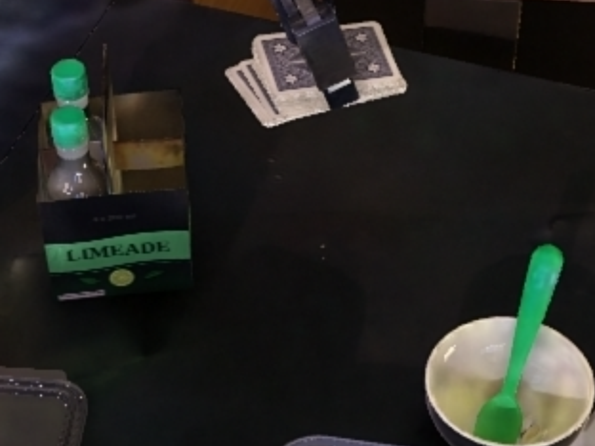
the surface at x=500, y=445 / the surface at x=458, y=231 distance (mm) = 265
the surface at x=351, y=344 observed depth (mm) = 1190
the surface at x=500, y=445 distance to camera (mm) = 1044
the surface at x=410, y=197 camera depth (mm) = 1296
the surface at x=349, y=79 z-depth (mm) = 1028
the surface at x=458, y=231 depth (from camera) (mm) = 1269
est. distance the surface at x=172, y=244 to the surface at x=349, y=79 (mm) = 233
